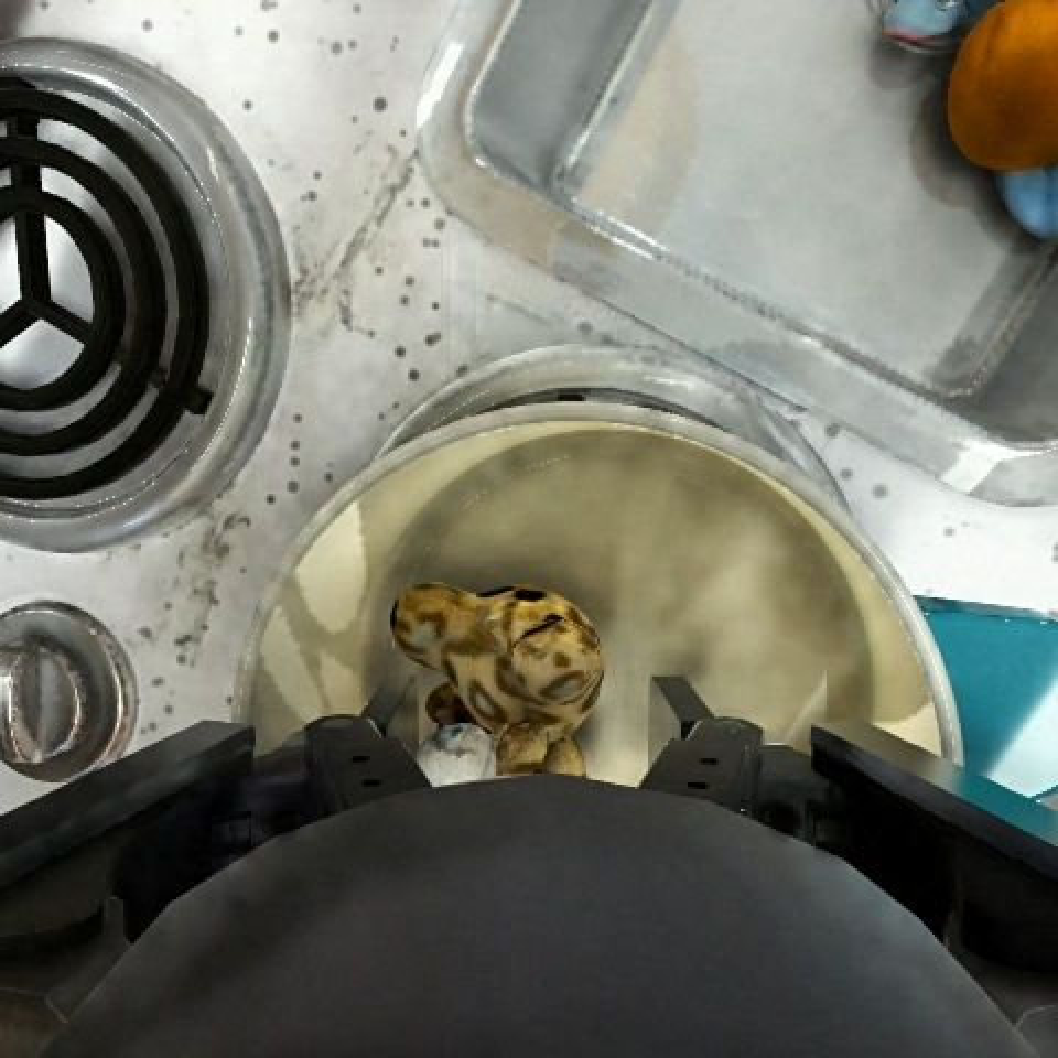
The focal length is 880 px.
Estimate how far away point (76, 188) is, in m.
0.230
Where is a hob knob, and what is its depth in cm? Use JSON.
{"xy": [34, 710], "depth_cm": 24.4}
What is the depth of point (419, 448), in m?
0.145
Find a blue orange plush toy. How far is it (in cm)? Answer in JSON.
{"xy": [1050, 76], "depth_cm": 21.3}
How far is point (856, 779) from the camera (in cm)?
12.8
